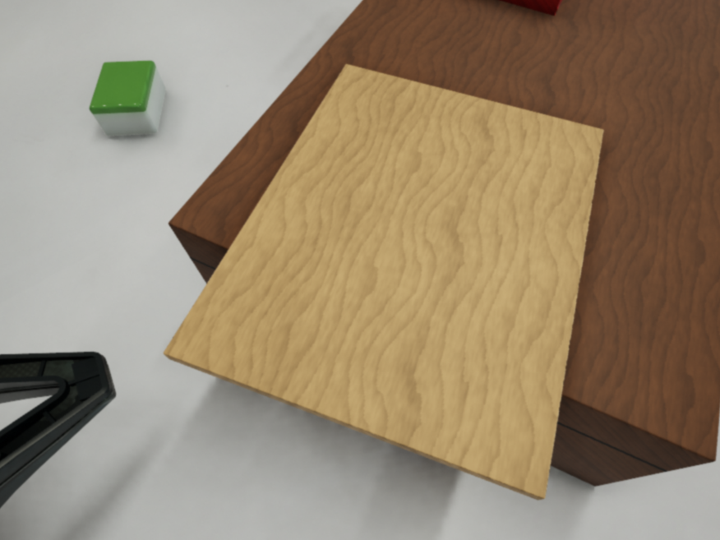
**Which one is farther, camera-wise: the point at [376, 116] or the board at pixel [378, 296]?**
The farther one is the point at [376, 116].

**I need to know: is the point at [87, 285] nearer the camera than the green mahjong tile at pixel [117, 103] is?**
yep

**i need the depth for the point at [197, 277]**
Estimated at 11.2 inches.

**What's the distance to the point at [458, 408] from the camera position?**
Its depth is about 5.8 inches.

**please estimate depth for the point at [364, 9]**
I'd estimate 10.7 inches.

